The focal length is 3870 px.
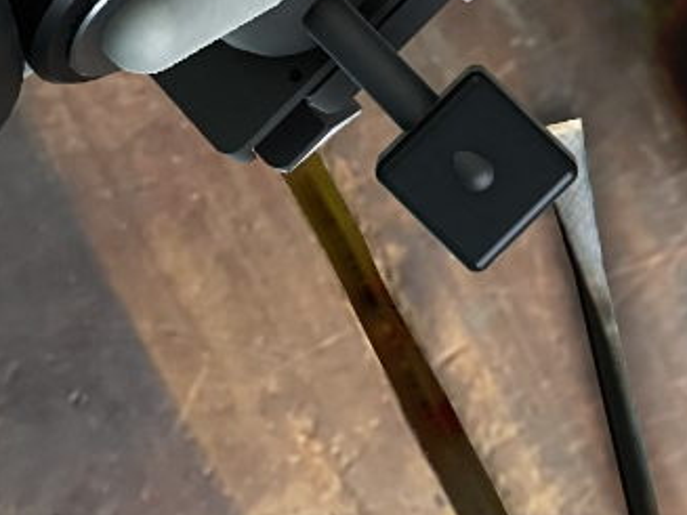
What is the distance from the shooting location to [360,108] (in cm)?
118.9

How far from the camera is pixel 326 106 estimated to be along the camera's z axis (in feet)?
3.641

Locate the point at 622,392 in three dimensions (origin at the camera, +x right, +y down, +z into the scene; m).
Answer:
(0.086, 0.041, 1.191)

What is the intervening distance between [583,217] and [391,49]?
156mm

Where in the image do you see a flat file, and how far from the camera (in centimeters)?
[614,381], 119.2 centimeters

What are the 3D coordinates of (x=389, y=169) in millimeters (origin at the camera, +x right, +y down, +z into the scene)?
(13, -24, 1059)

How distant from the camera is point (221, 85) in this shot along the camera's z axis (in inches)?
43.35

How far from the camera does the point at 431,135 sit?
1.057 metres

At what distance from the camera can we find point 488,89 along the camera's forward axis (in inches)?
41.52

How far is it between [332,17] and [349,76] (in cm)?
4.3

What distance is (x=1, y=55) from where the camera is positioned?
3.205 feet

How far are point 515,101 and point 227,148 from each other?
8.8 centimetres

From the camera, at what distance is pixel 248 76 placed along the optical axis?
109.9 centimetres

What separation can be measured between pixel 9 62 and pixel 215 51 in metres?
0.128

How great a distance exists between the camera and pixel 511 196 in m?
1.059
